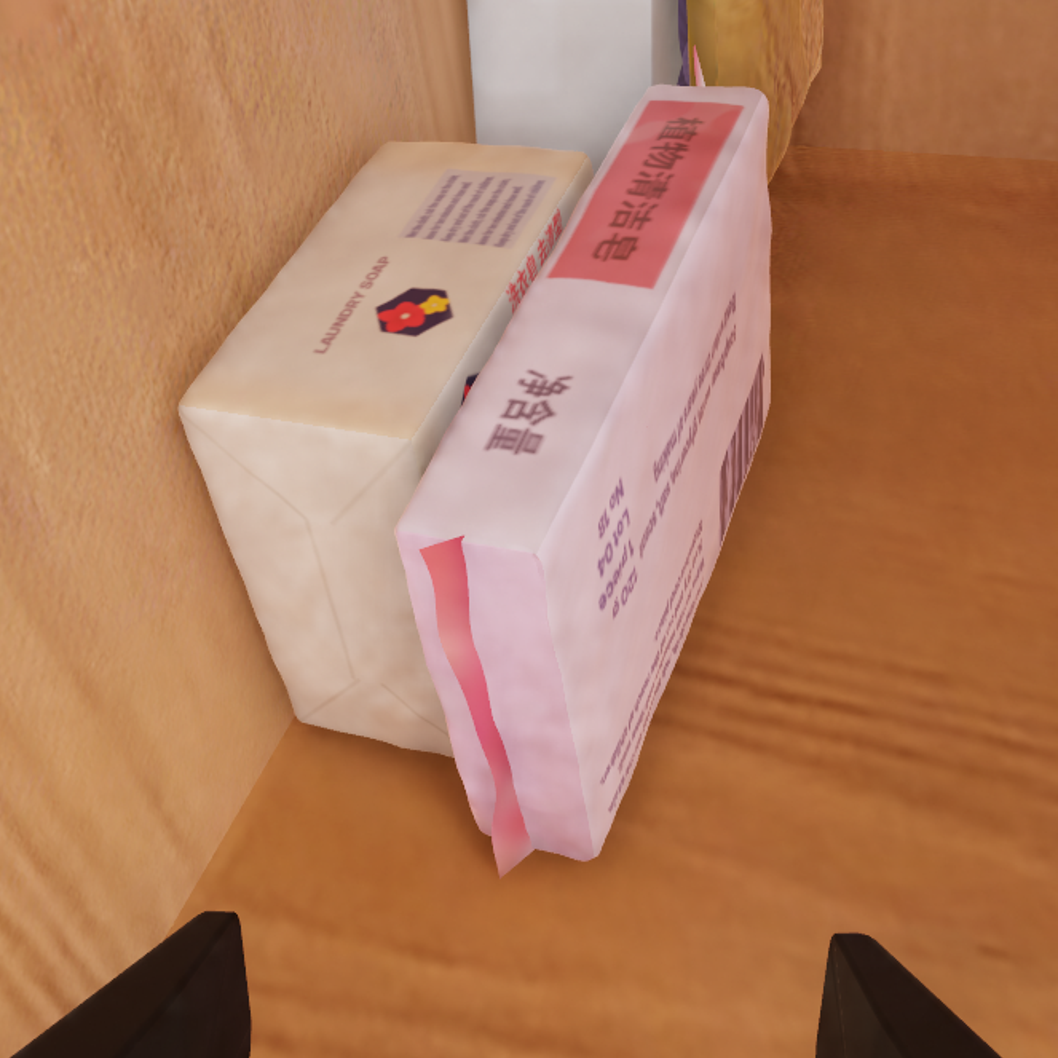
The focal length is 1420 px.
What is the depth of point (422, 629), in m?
0.185
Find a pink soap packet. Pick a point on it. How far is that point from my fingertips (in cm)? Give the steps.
Where the fingertips would meet: pixel (531, 980), depth ≈ 11.6 cm
Pink soap packet: pixel (586, 564), depth ≈ 18.1 cm
Forward = object depth − fingertip depth = 18.1 − 11.6 = 6.5 cm
Right of the fingertips ≈ 0.9 cm
Down from the fingertips ≈ -3.6 cm
Total distance = √(forward² + right² + down²) = √(6.5² + 0.9² + (-3.6)²) = 7.5 cm
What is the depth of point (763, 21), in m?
0.249
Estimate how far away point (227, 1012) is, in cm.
11.1
